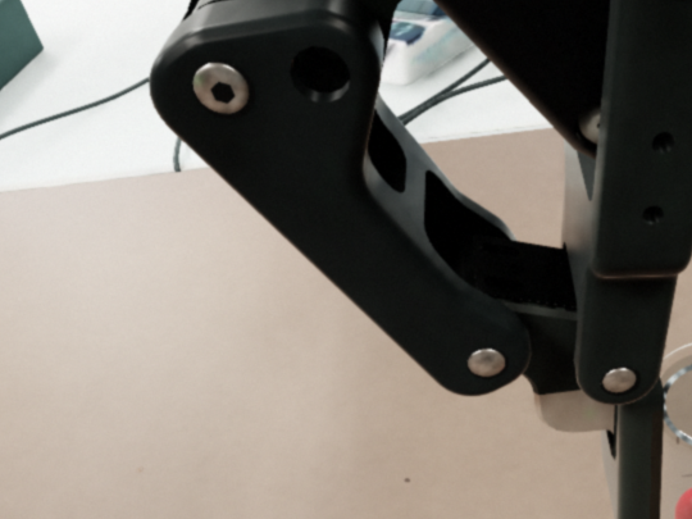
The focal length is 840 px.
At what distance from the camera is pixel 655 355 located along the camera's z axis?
0.108 m

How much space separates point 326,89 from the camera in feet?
0.307

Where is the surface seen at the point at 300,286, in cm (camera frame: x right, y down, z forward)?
(-2.2, 1.6, 48.9)

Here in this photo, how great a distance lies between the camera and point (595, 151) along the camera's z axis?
9.7 cm

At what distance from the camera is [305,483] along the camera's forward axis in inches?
14.54

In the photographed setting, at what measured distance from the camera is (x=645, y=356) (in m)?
0.108

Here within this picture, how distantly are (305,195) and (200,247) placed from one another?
0.451 metres

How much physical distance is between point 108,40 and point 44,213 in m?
0.308

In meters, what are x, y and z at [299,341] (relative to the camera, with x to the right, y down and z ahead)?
(-0.022, 0.043, 0.449)

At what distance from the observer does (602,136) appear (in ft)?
0.292

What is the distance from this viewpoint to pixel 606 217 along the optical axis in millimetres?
92

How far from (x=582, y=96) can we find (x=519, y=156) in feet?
1.555

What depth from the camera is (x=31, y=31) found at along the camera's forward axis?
33.93 inches

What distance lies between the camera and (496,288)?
0.114 metres

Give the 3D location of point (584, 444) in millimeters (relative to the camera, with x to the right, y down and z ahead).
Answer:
(103, 80, 348)

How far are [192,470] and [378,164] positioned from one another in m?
0.304
